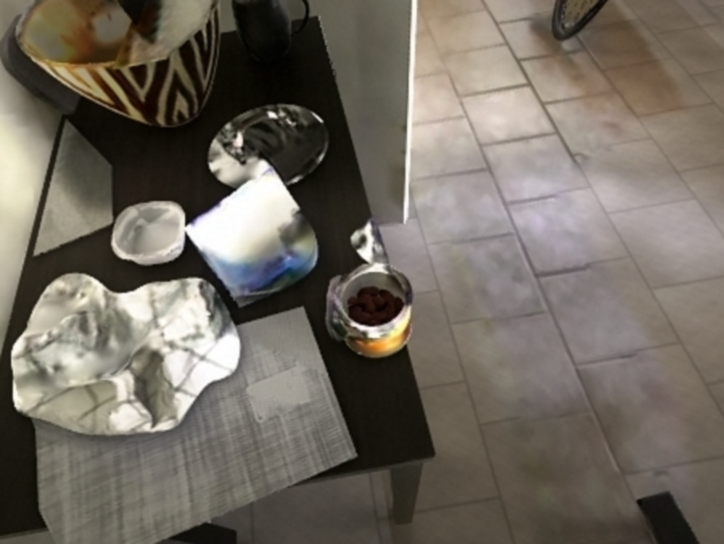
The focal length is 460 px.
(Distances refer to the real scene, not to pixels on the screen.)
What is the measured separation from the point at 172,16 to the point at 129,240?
0.985 feet

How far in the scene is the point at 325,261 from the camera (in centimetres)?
59.6

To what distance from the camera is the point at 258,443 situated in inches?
18.22

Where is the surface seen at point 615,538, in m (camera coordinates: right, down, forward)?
(0.588, 0.621, 1.029)

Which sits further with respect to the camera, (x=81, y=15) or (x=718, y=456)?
(x=718, y=456)

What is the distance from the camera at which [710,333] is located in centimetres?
130.4

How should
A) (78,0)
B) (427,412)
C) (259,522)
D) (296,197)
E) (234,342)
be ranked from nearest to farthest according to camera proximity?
(234,342) < (296,197) < (78,0) < (259,522) < (427,412)

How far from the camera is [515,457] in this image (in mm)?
1147

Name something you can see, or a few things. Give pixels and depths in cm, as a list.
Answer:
- place mat (253, 412): 48.2 cm
- wavy-edged silver-white sheet (69, 353): 48.0 cm
- shiny round disc (234, 152): 69.9 cm
- plastic tub (143, 227): 65.0 cm

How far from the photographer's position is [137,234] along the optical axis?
644mm

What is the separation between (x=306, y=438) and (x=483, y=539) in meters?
0.821

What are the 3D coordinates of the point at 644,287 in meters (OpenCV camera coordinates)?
(0.856, 0.051, 1.406)

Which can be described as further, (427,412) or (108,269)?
(427,412)

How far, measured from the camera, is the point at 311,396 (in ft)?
1.601

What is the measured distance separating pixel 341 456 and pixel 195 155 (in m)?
0.521

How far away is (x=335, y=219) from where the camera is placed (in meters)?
0.636

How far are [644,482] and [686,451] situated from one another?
5.57 inches

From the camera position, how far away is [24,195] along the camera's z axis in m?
0.680
